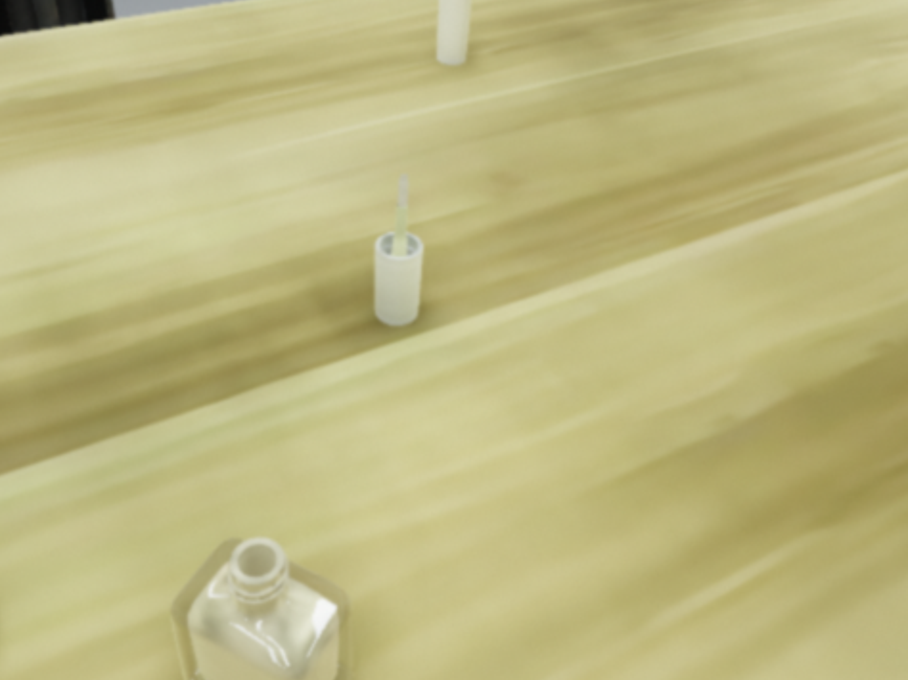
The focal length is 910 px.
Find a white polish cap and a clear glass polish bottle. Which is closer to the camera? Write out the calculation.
White polish cap: pixel (405, 278), depth ≈ 30.1 cm
Clear glass polish bottle: pixel (272, 633), depth ≈ 18.3 cm
Compare the depths: 18.3 < 30.1
Answer: clear glass polish bottle
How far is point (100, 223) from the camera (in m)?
0.35
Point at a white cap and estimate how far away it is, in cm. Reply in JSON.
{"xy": [458, 18], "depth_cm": 46.7}
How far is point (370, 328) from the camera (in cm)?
31.2
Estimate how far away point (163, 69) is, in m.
0.46
